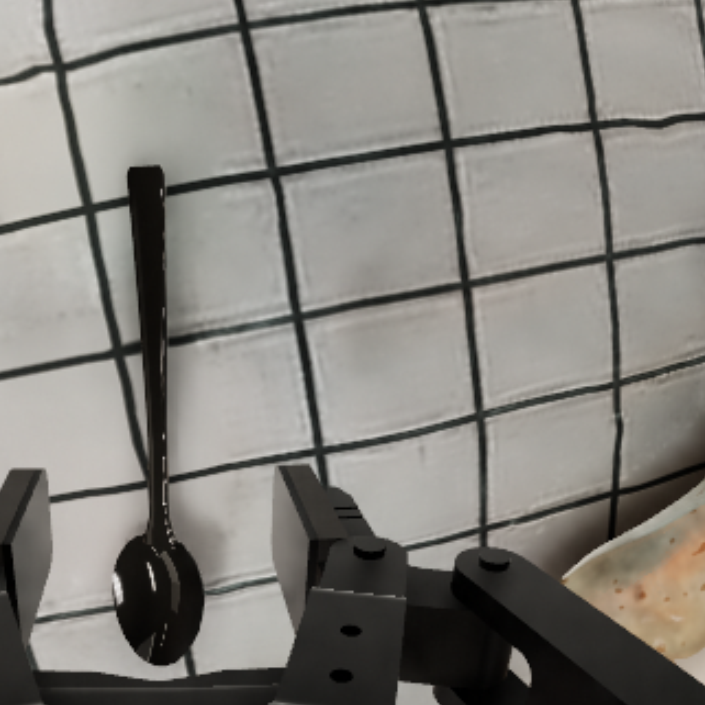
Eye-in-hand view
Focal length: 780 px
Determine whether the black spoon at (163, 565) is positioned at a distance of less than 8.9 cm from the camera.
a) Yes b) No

b

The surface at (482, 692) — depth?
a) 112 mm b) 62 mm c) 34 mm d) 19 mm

a

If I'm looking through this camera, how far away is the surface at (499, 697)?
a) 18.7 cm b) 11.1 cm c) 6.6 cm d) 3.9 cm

b

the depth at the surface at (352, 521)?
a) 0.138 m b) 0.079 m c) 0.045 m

a

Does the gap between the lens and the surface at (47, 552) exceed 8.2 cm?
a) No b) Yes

b

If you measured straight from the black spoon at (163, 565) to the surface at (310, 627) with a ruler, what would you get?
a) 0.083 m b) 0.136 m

b

